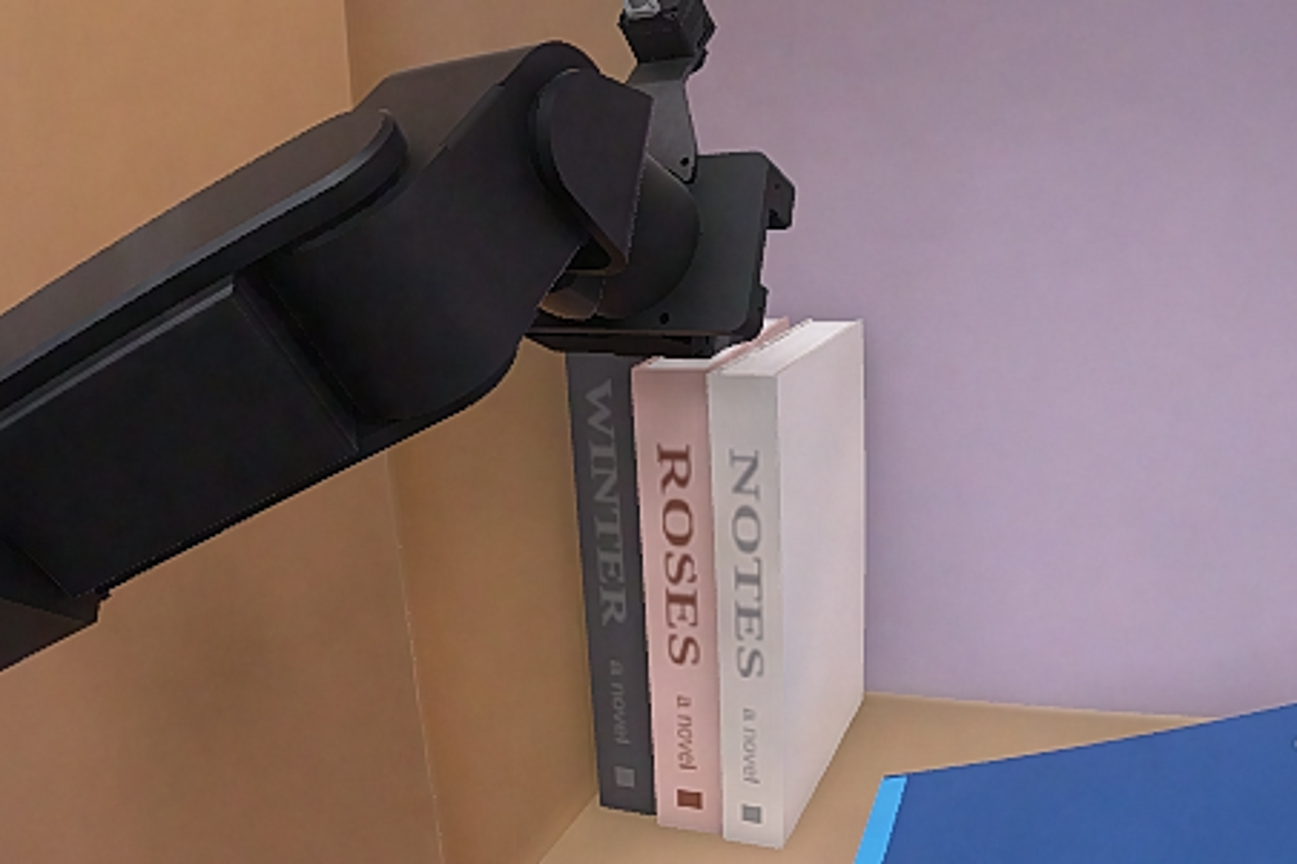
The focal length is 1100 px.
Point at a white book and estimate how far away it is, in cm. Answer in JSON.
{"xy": [796, 397], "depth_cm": 47.9}
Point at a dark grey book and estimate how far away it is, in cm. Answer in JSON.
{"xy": [624, 655], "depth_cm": 53.1}
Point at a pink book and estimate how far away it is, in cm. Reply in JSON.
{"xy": [687, 762], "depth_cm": 52.3}
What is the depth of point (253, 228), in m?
0.25
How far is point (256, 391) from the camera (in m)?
0.27
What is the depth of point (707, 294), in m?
0.36
